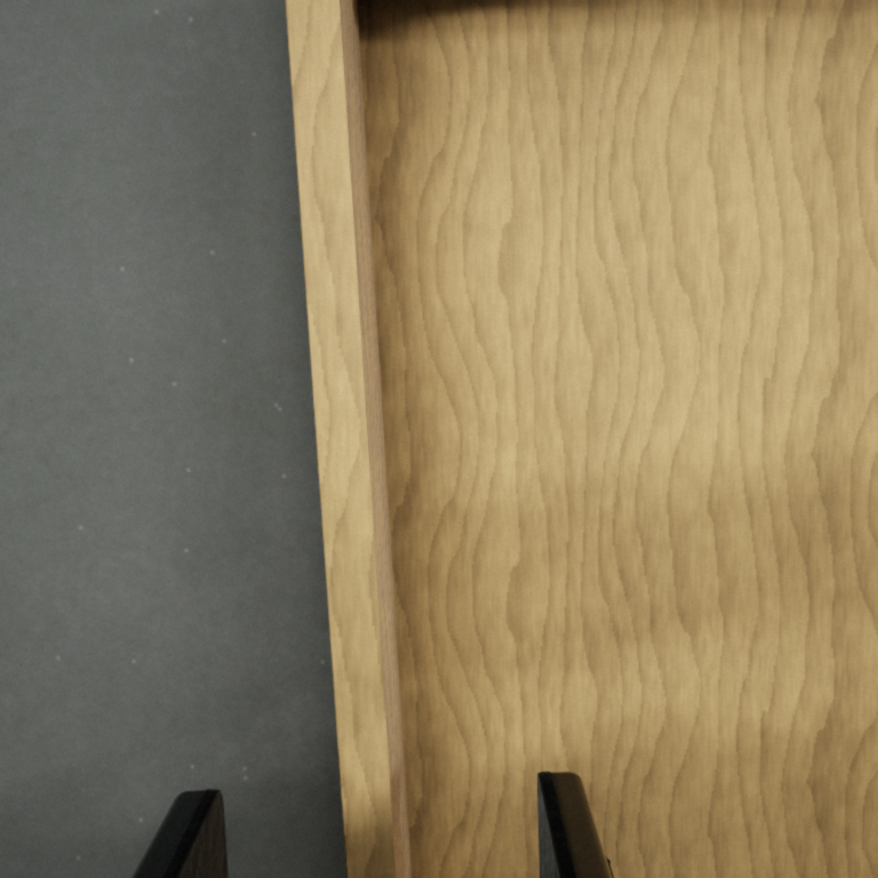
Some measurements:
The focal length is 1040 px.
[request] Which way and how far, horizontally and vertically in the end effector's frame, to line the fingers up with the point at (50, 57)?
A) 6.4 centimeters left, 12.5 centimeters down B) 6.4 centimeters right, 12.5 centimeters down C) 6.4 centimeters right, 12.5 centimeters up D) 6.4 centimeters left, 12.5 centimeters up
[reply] D
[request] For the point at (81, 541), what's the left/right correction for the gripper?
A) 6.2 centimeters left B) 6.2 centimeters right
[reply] A
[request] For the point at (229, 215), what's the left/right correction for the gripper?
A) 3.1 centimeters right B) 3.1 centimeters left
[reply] B
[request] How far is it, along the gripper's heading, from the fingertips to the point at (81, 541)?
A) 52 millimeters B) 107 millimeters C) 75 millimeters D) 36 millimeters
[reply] A
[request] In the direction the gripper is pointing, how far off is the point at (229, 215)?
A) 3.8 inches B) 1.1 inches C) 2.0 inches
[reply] C
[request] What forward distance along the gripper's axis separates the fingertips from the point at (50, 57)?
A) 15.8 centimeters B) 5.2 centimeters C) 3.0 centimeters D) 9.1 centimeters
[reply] B
